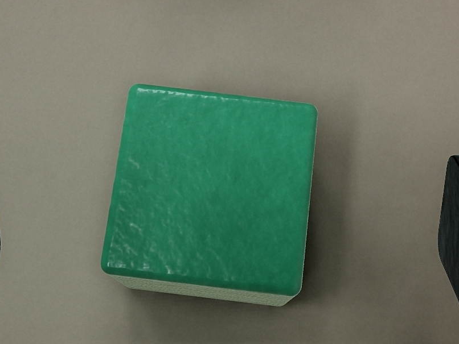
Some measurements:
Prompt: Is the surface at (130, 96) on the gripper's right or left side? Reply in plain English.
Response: Left, judging by the image.

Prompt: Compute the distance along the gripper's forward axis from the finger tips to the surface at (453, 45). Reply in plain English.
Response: 101 mm in the pointing direction.

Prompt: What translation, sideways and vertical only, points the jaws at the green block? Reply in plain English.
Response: Approximately 11 mm to the left and 22 mm down.

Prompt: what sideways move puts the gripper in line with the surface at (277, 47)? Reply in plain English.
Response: Roughly 17 mm to the right.

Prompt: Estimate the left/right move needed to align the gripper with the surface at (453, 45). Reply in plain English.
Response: Estimate: 75 mm to the right.

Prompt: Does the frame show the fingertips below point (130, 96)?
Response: Yes.

